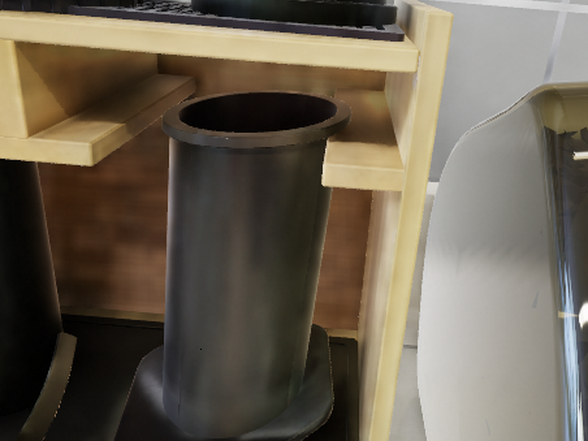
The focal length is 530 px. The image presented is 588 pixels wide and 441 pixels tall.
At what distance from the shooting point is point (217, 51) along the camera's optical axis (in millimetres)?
148

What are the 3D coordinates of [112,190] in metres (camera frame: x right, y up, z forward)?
(-0.100, 0.017, 0.303)

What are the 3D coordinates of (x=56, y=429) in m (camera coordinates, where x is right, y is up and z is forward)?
(-0.107, -0.095, 0.250)

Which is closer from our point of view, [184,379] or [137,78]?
[184,379]

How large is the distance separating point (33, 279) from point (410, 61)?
7.46 inches

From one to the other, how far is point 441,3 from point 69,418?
27.1 cm

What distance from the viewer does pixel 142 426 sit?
0.225m

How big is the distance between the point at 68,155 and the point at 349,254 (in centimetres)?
17.5

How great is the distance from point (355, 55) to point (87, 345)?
23.5cm

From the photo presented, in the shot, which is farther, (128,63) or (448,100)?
(448,100)

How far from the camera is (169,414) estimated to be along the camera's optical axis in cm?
22.7

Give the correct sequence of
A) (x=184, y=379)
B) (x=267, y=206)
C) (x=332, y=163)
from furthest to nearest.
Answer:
(x=184, y=379) > (x=267, y=206) > (x=332, y=163)

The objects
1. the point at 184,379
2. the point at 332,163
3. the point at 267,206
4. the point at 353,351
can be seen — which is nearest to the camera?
the point at 332,163

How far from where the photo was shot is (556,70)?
0.273 m

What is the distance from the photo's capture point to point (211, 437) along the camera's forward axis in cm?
21.9

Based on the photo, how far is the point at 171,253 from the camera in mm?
204

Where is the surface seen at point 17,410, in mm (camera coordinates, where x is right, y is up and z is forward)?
(-127, -88, 257)

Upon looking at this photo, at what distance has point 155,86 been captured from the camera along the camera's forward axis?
0.805 feet

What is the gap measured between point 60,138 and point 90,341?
0.569 ft

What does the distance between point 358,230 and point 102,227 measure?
0.146 metres

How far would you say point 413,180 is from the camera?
157mm

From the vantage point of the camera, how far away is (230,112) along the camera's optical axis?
0.745 ft

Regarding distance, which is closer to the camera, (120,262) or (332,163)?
(332,163)
